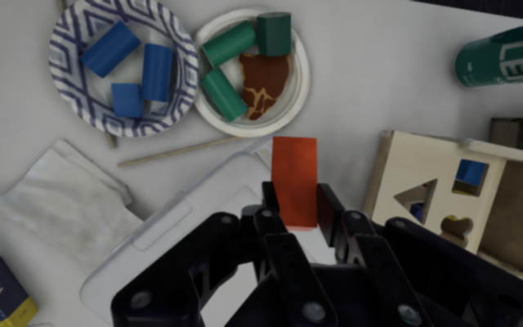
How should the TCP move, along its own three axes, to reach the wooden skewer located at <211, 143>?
left by 7.5 cm, down by 1.9 cm, forward by 18.8 cm

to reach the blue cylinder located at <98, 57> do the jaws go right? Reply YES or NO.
NO

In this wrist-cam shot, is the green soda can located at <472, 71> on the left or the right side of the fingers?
right

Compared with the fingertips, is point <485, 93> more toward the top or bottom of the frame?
top

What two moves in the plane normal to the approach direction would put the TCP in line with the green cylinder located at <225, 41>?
left by 5.1 cm, up by 10.1 cm

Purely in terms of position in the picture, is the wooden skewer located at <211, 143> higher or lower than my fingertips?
higher

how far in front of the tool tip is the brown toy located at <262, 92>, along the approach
19.6 cm

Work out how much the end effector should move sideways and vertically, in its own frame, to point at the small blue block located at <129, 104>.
left by 16.4 cm, up by 3.4 cm

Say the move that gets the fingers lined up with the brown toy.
left by 0.9 cm, up by 4.4 cm

